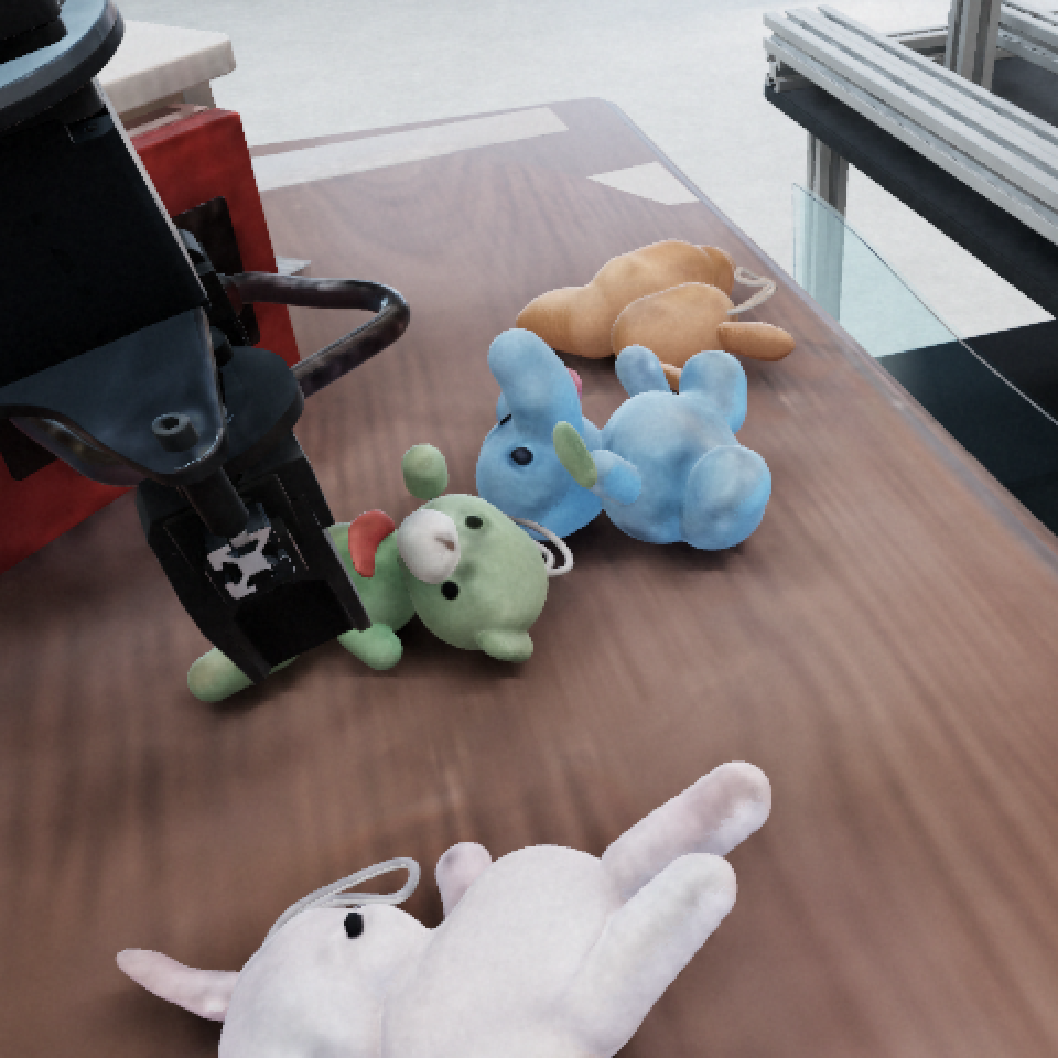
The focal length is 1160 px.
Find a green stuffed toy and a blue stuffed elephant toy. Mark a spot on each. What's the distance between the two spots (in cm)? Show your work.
Green stuffed toy: at (430, 576), depth ≈ 24.5 cm
Blue stuffed elephant toy: at (695, 450), depth ≈ 28.1 cm
Difference in the image plane ≈ 6.4 cm
Depth difference = 28.1 - 24.5 = 3.6 cm
Straight-line distance = sqrt(difference in the image plane^2 + depth difference^2) = sqrt(6.4^2 + 3.6^2) = 7.3 cm
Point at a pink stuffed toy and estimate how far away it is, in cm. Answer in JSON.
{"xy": [534, 935], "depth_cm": 17.1}
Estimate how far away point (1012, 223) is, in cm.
48.9
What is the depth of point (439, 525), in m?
0.25
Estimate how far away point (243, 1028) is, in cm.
16.9
